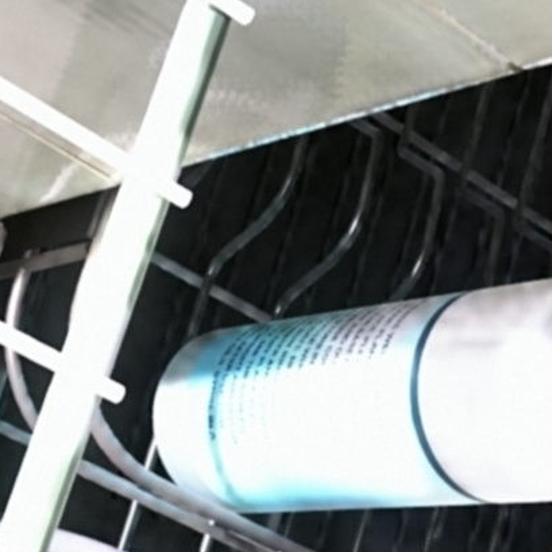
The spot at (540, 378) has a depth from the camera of 55.3 cm.
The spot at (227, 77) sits 49.3 cm from the camera.
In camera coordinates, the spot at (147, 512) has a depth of 73.3 cm.
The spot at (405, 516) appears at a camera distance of 80.0 cm.
